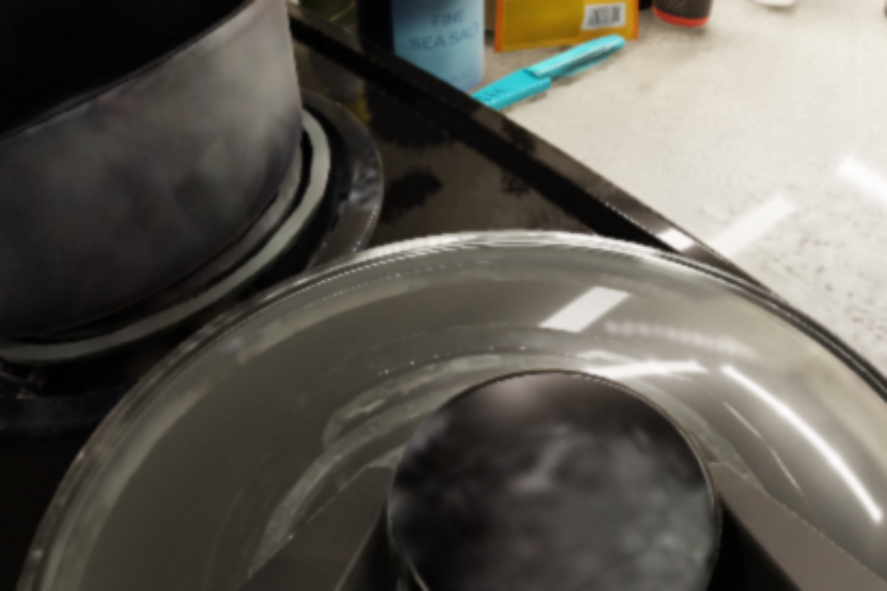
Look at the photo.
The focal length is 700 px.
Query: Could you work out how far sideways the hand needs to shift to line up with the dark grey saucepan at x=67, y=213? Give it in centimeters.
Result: Left by 13.3 cm.
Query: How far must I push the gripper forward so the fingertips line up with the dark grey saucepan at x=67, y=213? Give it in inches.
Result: 4.2 in.
